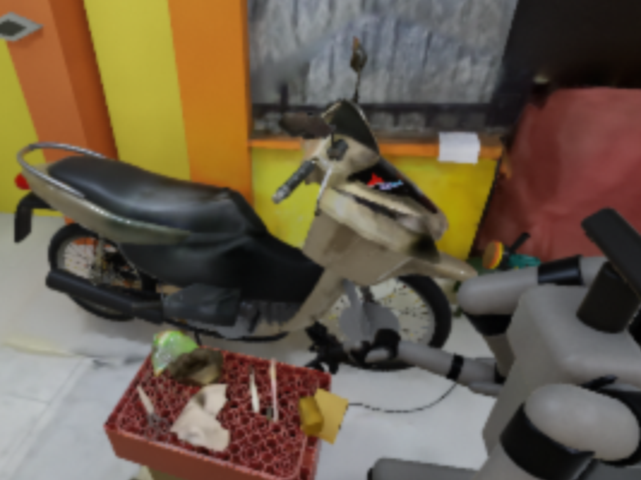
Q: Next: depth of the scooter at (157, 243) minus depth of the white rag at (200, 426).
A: ~65 cm
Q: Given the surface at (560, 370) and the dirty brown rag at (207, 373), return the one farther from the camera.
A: the dirty brown rag at (207, 373)
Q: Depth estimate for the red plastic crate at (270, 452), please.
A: ~88 cm
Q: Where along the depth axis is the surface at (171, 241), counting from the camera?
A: ~153 cm
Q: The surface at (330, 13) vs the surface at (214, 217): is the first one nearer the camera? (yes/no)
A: no
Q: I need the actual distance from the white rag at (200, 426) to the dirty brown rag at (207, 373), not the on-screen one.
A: ~13 cm
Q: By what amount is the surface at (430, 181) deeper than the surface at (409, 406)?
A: ~54 cm
